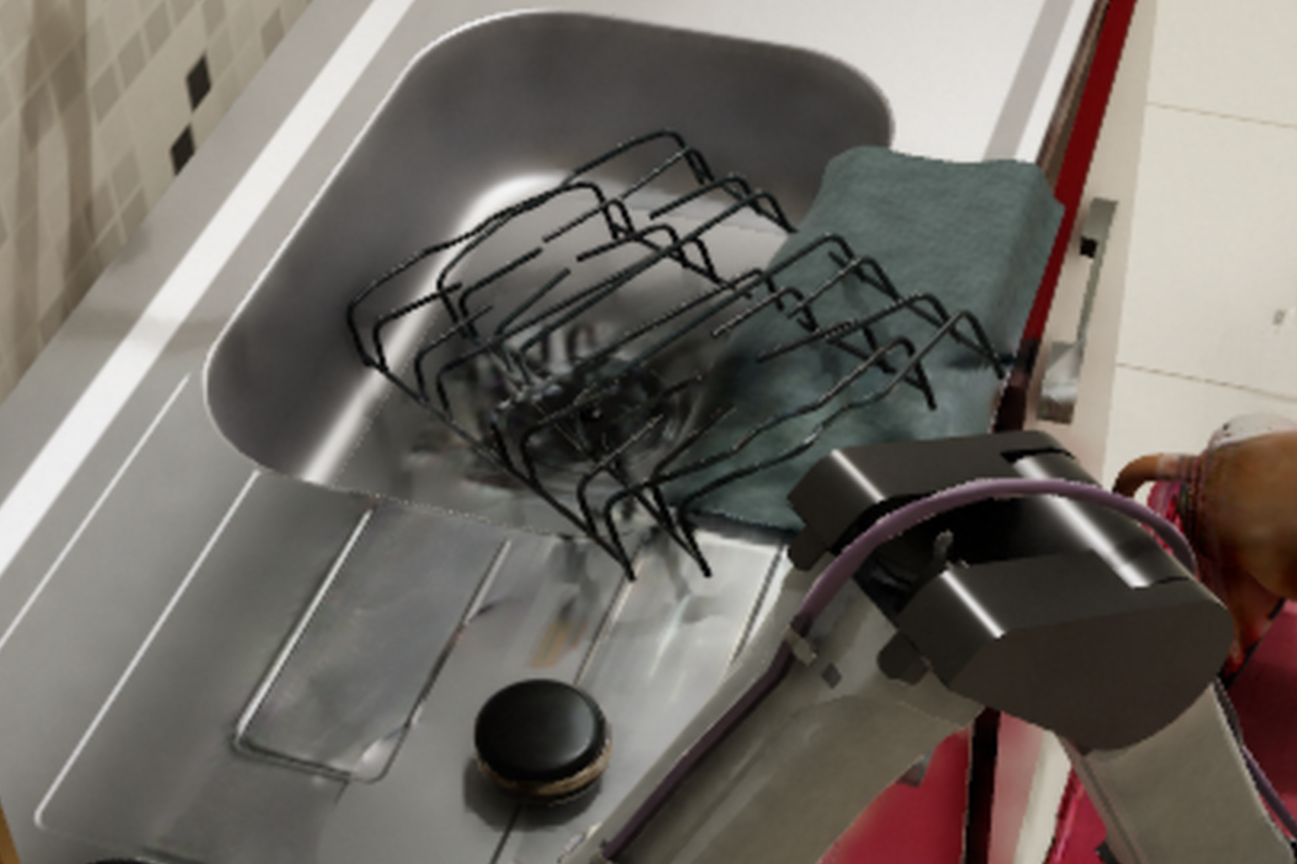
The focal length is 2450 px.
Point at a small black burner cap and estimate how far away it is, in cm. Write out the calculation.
Location: (552, 744)
Opposite edges: (475, 731), (602, 731)
Apparent span = 602 - 475 = 127 px
True span ≈ 6.3 cm
Distance = focal length * true span / apparent span = 2450 * 6.3 / 127 = 121.5 cm
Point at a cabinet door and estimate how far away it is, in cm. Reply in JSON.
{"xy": [1062, 320], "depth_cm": 160.0}
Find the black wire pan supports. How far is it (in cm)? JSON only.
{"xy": [591, 530], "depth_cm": 131.0}
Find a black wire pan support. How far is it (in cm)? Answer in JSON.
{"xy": [983, 349], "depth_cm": 134.0}
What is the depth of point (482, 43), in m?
1.715
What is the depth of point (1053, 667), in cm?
74.4
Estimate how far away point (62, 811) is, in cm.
121.7
